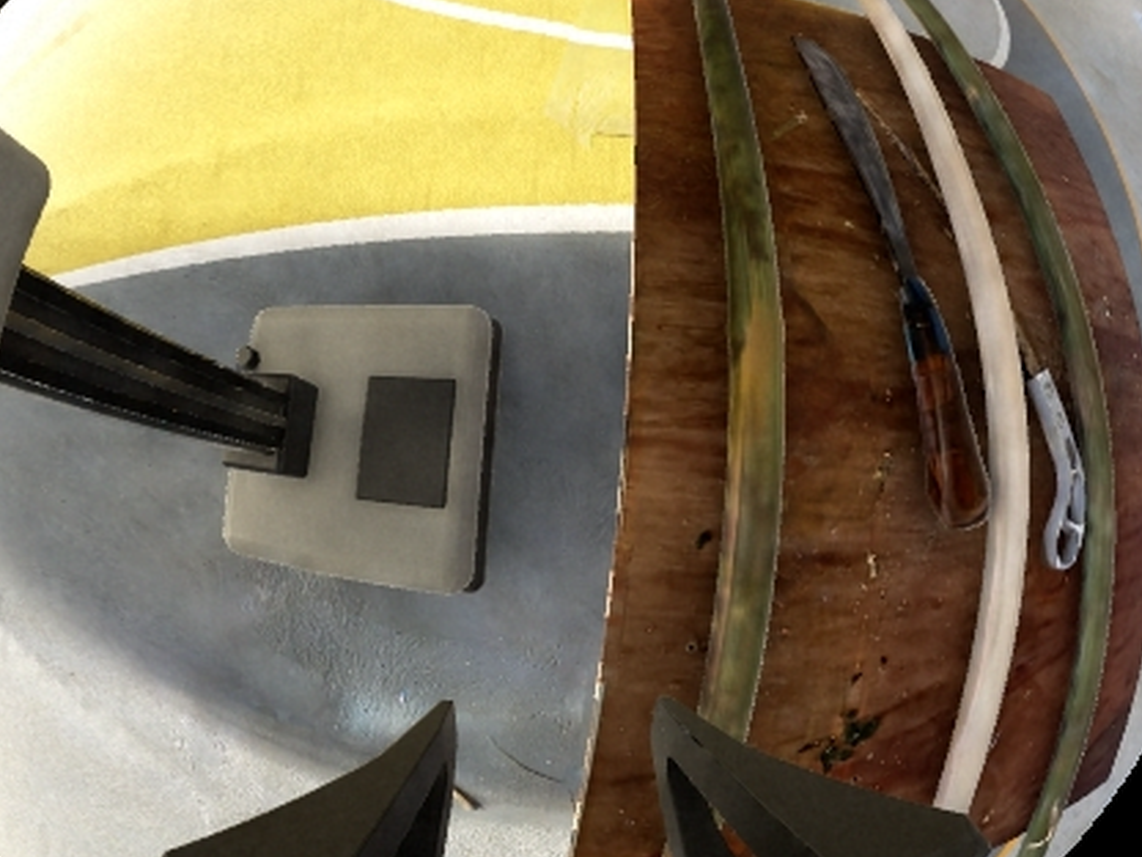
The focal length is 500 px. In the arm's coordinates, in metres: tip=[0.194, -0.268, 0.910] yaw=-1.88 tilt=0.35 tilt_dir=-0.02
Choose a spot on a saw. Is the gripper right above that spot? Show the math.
Saw: pixel (1058, 421)
Where the gripper would land: (578, 530)
Offset right in the image ≈ 0.320 m
Offset up in the image ≈ 0.071 m
Image right, in the arm's axes = (cos(yaw), sin(yaw)) = (cos(-1.88), sin(-1.88)) = (-0.304, -0.953)
Image up, in the arm's axes = (-sin(yaw), cos(yaw)) = (0.953, -0.304)
Move = offset right × image right + offset up × image up = 0.320 × (-0.304, -0.953) + 0.071 × (0.953, -0.304) = (-0.030, -0.327) m
New position = tip + move = (0.194, -0.268) + (-0.030, -0.327) = (0.164, -0.595) m
Length of the move = √((-0.030)² + (-0.327)²) = 0.328 m
Lined up (within 0.02 m)? 0.328 ≥ 0.02, so no
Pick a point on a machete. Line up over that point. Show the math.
Machete: pixel (959, 473)
Where the gripper would land: (578, 530)
Offset right in the image ≈ 0.198 m
Offset up in the image ≈ 0.051 m
Image right, in the arm's axes = (cos(yaw), sin(yaw)) = (cos(-1.88), sin(-1.88)) = (-0.304, -0.953)
Image up, in the arm's axes = (-sin(yaw), cos(yaw)) = (0.953, -0.304)
Move = offset right × image right + offset up × image up = 0.198 × (-0.304, -0.953) + 0.051 × (0.953, -0.304) = (-0.012, -0.204) m
New position = tip + move = (0.194, -0.268) + (-0.012, -0.204) = (0.182, -0.472) m
Length of the move = √((-0.012)² + (-0.204)²) = 0.204 m
Already lined up (within 0.02 m)? 0.204 ≥ 0.02, so no
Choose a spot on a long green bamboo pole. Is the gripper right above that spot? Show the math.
Long green bamboo pole: pixel (1069, 289)
Where the gripper would land: (578, 530)
Offset right in the image ≈ 0.357 m
Offset up in the image ≈ 0.158 m
Image right, in the arm's axes = (cos(yaw), sin(yaw)) = (cos(-1.88), sin(-1.88)) = (-0.304, -0.953)
Image up, in the arm's axes = (-sin(yaw), cos(yaw)) = (0.953, -0.304)
Move = offset right × image right + offset up × image up = 0.357 × (-0.304, -0.953) + 0.158 × (0.953, -0.304) = (0.042, -0.388) m
New position = tip + move = (0.194, -0.268) + (0.042, -0.388) = (0.236, -0.656) m
Length of the move = √(0.042² + (-0.388)²) = 0.390 m
Lined up (within 0.02 m)? 0.390 ≥ 0.02, so no
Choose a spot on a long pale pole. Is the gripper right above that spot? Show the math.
Long pale pole: pixel (1006, 446)
Where the gripper would land: (578, 530)
Offset right in the image ≈ 0.239 m
Offset up in the image ≈ 0.061 m
Image right, in the arm's axes = (cos(yaw), sin(yaw)) = (cos(-1.88), sin(-1.88)) = (-0.304, -0.953)
Image up, in the arm's axes = (-sin(yaw), cos(yaw)) = (0.953, -0.304)
Move = offset right × image right + offset up × image up = 0.239 × (-0.304, -0.953) + 0.061 × (0.953, -0.304) = (-0.015, -0.246) m
New position = tip + move = (0.194, -0.268) + (-0.015, -0.246) = (0.179, -0.514) m
Length of the move = √((-0.015)² + (-0.246)²) = 0.246 m
Lined up (within 0.02 m)? 0.246 ≥ 0.02, so no
